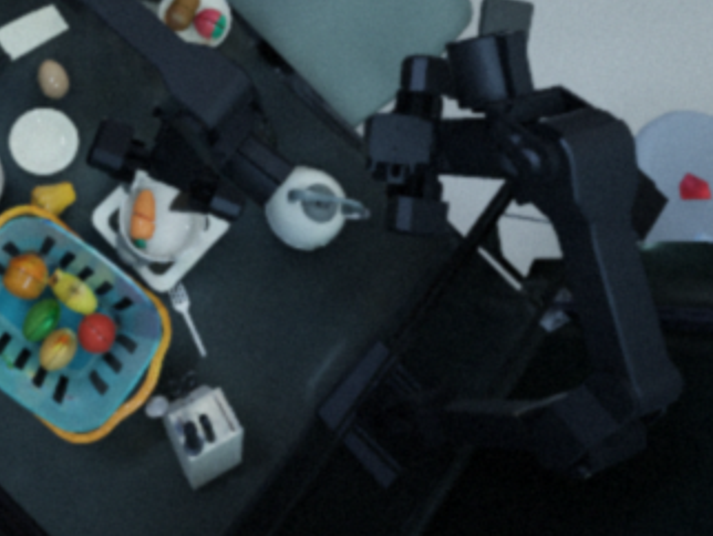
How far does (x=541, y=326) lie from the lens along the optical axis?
1.138 m

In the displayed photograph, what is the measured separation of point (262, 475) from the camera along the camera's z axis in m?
0.938

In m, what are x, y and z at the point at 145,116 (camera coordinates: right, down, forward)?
(-0.314, -0.225, 0.857)

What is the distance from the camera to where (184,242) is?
84.5 cm

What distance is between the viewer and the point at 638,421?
646 millimetres

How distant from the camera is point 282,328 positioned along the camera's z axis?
95.7 centimetres

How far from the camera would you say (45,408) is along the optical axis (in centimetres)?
69.3

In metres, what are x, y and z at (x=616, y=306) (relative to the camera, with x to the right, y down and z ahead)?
(0.176, 0.016, 0.552)

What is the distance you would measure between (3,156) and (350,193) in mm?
541

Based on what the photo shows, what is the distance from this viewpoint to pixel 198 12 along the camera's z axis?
2.931 feet

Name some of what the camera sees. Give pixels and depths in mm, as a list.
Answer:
- teal basket (63,417): 706 mm
- white toy kettle (288,193): 876 mm
- white saucer (32,145): 776 mm
- knife (16,38): 757 mm

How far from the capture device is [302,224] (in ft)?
2.987
